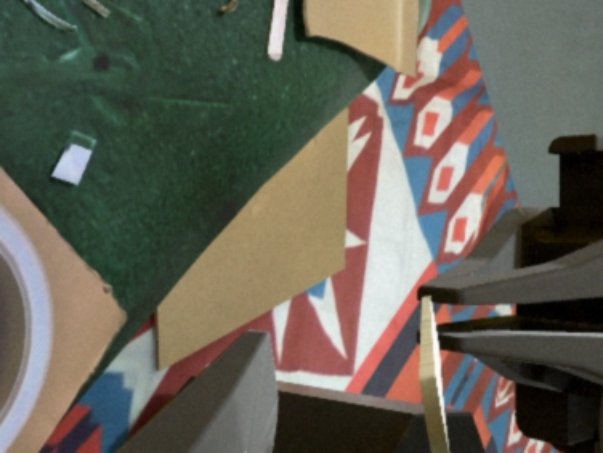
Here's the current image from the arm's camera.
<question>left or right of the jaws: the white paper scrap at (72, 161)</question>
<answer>left</answer>
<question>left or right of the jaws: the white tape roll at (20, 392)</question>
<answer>left</answer>
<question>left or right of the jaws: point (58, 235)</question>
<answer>left</answer>
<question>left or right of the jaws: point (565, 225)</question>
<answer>right</answer>
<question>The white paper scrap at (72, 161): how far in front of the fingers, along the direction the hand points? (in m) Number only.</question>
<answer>0.173</answer>
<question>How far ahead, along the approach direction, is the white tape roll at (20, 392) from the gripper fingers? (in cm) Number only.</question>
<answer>9.9</answer>
